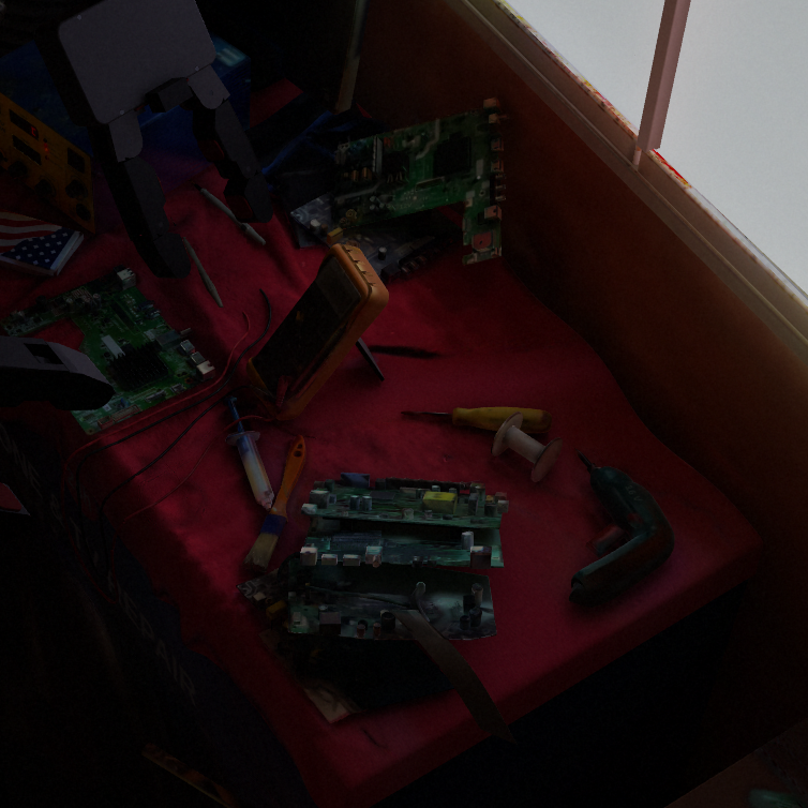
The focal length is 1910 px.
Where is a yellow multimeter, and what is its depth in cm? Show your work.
Position in the image: (322, 307)
Opposite edges: (279, 419), (381, 281)
Apparent size = sqrt((381 - 279)**2 + (419 - 281)**2) = 172 px
True size ~ 19.1 cm
Distance from the camera = focal length * true size / apparent size = 1910 * 19.1 / 172 = 212.1 cm
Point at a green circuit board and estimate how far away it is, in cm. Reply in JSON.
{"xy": [123, 354], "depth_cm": 209.7}
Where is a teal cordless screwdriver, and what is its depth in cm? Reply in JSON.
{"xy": [632, 560], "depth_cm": 195.3}
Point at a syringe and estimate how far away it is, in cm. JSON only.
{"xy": [251, 450], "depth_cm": 200.8}
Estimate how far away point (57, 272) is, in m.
2.145
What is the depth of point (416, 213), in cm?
226.3
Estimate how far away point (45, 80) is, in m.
2.173
